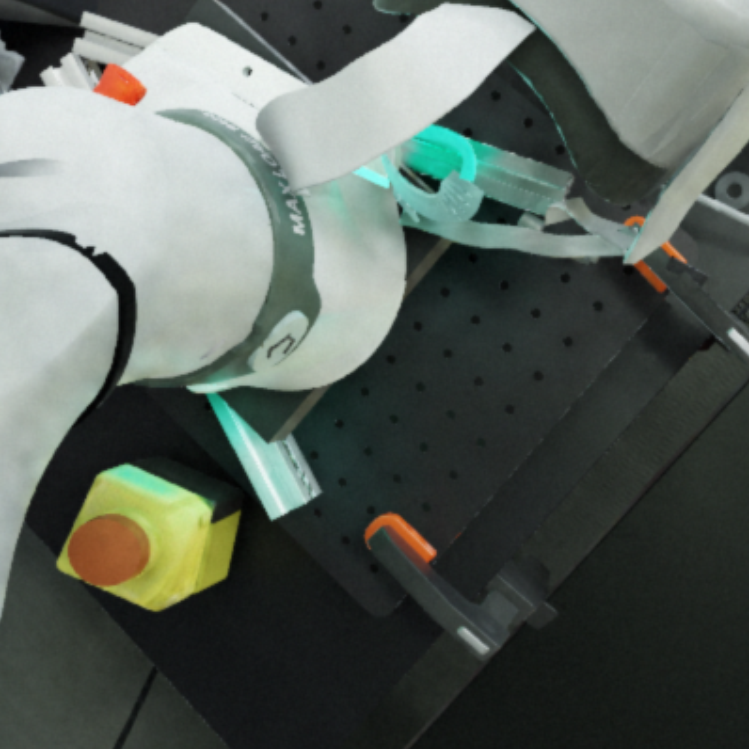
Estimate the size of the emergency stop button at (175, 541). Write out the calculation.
Real span ≈ 10.1 cm
Opposite edges: (84, 502), (229, 564)
Span in pixels = sqrt((229 - 84)^2 + (564 - 502)^2) = 158 px
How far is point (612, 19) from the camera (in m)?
0.321
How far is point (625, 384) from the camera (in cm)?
54.6
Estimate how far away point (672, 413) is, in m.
1.262
